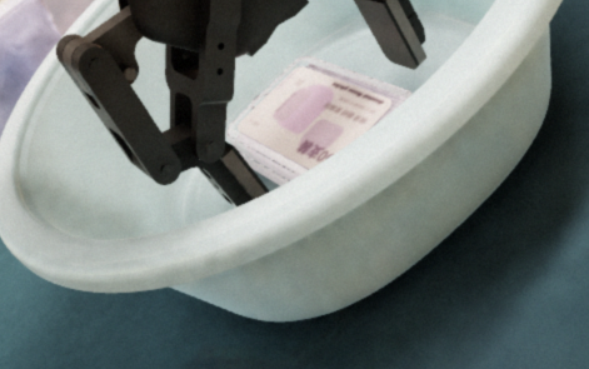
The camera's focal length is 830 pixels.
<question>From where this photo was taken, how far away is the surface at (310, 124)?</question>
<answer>355 mm</answer>
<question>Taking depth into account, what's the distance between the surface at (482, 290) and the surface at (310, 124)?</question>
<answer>109 mm</answer>
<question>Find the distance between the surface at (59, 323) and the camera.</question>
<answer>405 mm</answer>
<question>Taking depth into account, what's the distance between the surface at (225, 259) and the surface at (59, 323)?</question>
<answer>197 mm</answer>
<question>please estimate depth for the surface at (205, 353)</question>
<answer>338 mm</answer>
